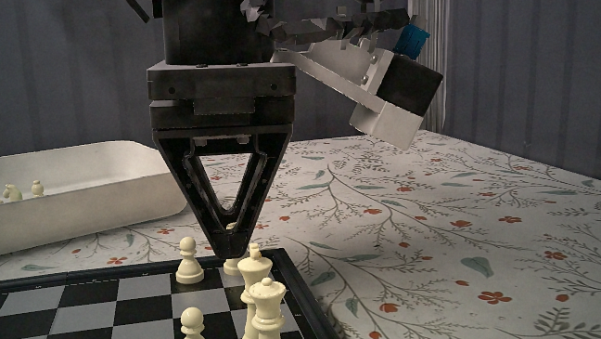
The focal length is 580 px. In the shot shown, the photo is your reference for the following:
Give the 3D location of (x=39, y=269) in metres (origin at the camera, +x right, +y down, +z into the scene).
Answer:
(-0.179, 0.069, 0.396)

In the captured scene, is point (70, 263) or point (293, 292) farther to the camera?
point (70, 263)

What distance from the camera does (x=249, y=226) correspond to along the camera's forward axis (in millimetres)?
308

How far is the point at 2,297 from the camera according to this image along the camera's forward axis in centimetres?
30.4

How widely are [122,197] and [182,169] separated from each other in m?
0.18

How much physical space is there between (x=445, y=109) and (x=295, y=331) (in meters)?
0.69

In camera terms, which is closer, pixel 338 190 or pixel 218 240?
pixel 218 240

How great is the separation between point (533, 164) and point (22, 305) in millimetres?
519

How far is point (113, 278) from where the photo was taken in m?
0.32

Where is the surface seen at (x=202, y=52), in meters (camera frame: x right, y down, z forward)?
(-0.046, -0.055, 0.274)

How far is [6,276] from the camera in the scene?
1.271 ft

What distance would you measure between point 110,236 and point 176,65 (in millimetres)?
224

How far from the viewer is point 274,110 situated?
0.28 m

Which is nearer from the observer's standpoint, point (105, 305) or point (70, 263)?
point (105, 305)

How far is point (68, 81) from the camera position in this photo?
2.526 ft

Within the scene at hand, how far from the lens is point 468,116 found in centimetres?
83.7

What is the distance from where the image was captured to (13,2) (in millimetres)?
731
